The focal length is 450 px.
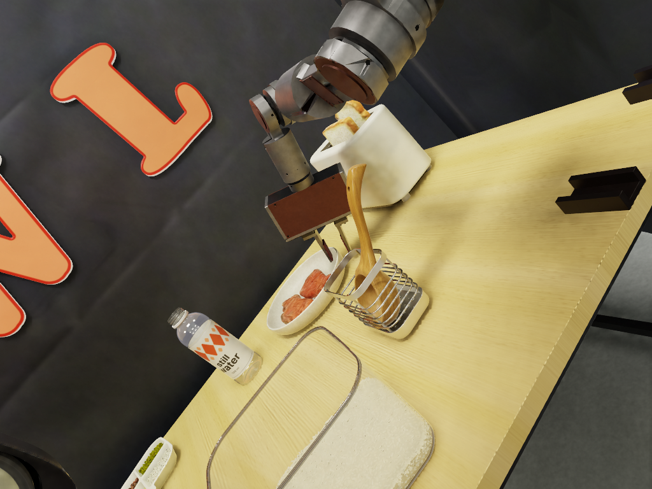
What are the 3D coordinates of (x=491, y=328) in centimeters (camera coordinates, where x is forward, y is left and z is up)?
(49.2, -17.9, -9.1)

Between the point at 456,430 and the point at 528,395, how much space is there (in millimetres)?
77

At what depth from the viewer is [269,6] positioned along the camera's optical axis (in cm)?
115.8

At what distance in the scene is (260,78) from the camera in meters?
1.16

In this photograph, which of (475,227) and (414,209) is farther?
(414,209)

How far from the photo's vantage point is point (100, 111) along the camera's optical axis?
3.243ft

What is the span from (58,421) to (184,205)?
550 mm

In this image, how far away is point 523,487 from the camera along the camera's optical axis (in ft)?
3.68

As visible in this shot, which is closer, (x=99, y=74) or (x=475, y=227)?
(x=475, y=227)

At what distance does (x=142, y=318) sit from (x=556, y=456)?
104.9 cm

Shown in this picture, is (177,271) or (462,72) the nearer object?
(177,271)

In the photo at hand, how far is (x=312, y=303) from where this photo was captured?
0.82 meters

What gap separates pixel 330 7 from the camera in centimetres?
122.1

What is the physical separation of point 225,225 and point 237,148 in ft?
0.64

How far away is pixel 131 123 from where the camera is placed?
3.340 feet

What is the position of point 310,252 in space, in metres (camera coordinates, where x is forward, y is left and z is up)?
(1.137, 0.039, -0.020)

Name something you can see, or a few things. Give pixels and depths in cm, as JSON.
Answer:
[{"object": "silver wire utensil holder", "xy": [400, 326], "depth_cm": 58.1}, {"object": "clear water bottle", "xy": [239, 363], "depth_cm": 86.0}, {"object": "wooden spoon", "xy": [371, 261], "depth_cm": 58.8}, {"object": "white bean tray", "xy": [166, 470], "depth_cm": 86.0}]

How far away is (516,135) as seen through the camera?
29.22 inches
